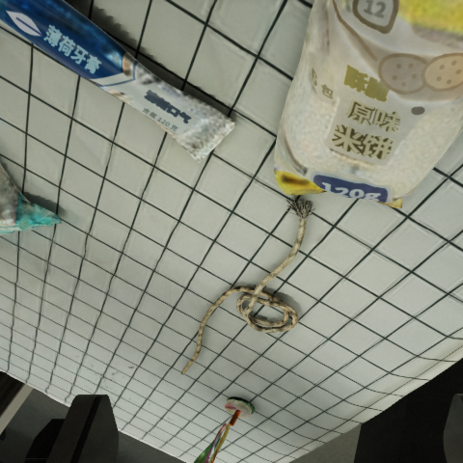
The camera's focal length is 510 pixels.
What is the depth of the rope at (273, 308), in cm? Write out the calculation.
Physical size: about 6.8 cm
Endpoints: (242, 285), (296, 324)
Apparent size = sqrt((296 - 242)^2 + (324 - 285)^2) = 67 px
Distance = focal length * physical size / apparent size = 510 * 6.8 / 67 = 51.8 cm
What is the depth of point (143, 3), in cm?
33.1
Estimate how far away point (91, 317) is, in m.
0.665
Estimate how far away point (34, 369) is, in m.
0.865
